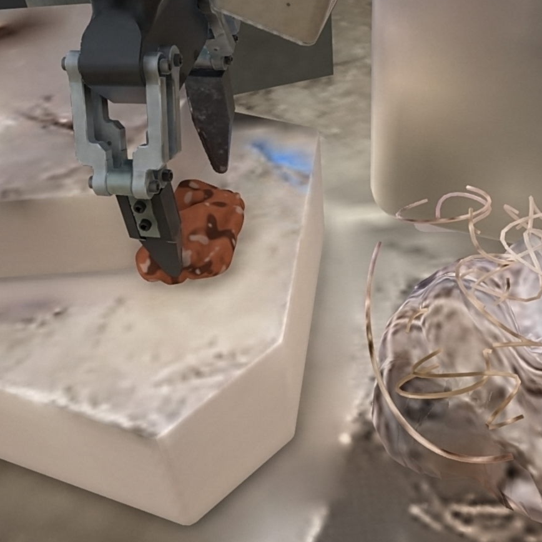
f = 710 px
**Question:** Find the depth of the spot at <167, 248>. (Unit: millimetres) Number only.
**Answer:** 318

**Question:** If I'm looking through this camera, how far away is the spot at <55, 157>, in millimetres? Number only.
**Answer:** 349

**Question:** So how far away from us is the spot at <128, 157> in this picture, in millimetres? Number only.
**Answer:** 344

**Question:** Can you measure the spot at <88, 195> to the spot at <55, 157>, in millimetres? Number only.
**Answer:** 38

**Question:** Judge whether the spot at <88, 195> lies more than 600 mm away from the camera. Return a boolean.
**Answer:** False

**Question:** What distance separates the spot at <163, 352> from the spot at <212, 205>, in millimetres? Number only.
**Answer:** 83

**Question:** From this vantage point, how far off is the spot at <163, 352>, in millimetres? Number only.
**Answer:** 325

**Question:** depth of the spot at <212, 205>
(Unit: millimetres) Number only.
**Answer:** 363

